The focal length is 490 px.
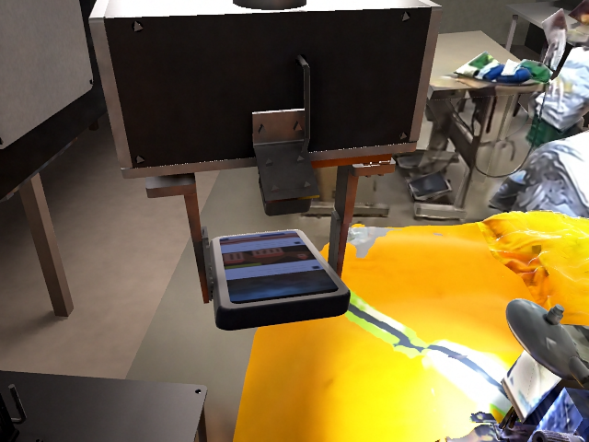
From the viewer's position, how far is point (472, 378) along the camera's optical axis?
21.31 inches

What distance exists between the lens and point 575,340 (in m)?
0.410

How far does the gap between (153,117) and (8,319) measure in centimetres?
183.3

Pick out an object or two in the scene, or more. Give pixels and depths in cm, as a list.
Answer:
- black phone (246,280): 31.7 cm
- grey gooseneck lamp (529,325): 38.5 cm

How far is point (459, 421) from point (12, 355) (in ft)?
5.153

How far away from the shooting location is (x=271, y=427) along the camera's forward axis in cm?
62.6

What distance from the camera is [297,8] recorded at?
222 mm

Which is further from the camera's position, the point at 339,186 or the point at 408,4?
the point at 339,186

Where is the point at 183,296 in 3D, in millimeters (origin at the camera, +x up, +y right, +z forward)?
(-293, -428, 1877)

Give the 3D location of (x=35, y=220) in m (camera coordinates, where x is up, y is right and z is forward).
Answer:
(0.001, -0.825, 1.549)

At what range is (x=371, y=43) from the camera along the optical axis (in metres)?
0.234

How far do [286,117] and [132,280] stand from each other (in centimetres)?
185.1

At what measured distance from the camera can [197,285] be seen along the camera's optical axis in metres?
1.937

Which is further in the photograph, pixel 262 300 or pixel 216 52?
pixel 262 300

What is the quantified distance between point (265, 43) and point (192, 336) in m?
1.592

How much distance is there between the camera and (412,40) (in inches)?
9.36

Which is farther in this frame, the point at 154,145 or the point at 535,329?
the point at 535,329

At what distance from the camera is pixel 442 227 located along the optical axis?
1.009m
